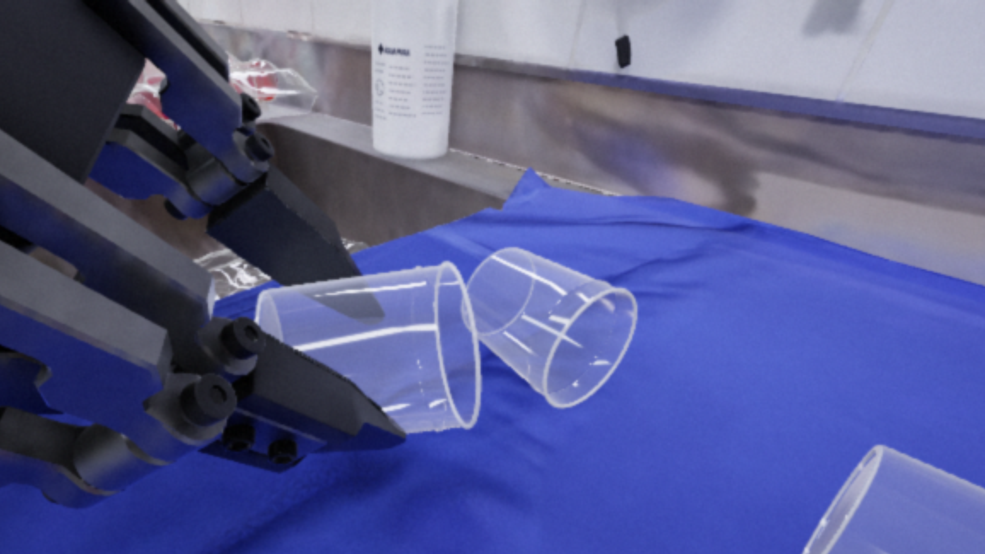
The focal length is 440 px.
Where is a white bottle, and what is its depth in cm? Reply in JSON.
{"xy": [413, 79], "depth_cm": 44.3}
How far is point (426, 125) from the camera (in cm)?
47.0
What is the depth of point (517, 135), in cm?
47.4
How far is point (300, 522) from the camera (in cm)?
12.5
